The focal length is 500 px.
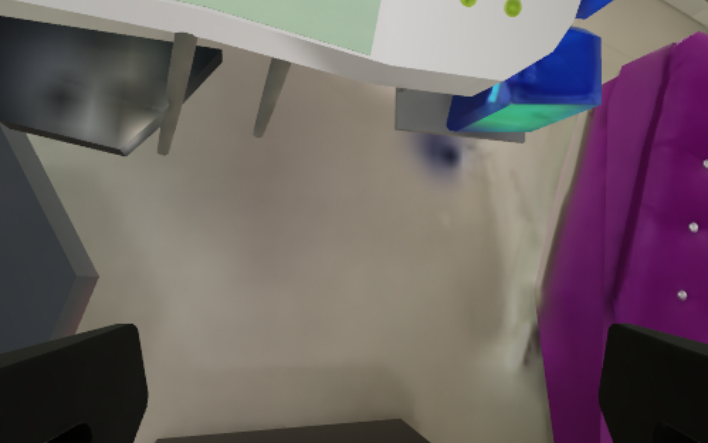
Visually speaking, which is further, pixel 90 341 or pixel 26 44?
pixel 26 44

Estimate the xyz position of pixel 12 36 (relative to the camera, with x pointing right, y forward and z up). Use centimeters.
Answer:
(-20.2, 30.2, 11.0)

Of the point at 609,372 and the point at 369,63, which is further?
the point at 369,63

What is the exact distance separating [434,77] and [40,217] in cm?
53.8

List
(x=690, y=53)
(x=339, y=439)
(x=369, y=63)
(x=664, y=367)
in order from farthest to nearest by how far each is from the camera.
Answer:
(x=690, y=53)
(x=339, y=439)
(x=369, y=63)
(x=664, y=367)

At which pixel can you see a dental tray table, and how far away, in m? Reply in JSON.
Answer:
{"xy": [494, 19], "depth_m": 0.294}

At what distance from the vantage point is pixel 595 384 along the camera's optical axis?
1011 mm

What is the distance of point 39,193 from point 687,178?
1117mm

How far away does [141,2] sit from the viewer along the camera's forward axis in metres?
0.259

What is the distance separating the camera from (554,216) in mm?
1231

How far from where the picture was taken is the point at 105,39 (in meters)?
0.314

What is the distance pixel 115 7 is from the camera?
0.888ft

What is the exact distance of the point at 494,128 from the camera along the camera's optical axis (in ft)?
1.646

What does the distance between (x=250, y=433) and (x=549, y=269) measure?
74.8 centimetres

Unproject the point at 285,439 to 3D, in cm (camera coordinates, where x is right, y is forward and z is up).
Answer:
(-12.5, 95.8, -40.5)

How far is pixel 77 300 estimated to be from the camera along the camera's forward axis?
26.10 inches

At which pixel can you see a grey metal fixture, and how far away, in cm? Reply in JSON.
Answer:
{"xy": [122, 70], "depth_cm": 31.8}

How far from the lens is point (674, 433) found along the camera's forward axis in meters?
0.062

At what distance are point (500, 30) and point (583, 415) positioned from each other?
1001 millimetres
